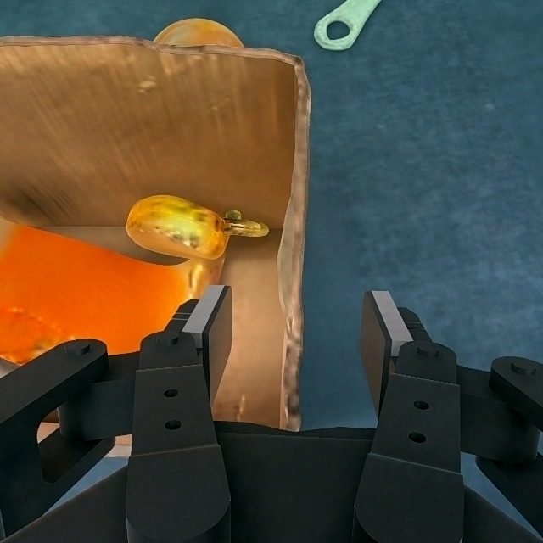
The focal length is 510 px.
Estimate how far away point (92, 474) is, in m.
0.288
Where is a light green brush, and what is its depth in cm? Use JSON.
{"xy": [353, 17], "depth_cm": 36.9}
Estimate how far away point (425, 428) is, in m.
0.077
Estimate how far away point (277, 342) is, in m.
0.301
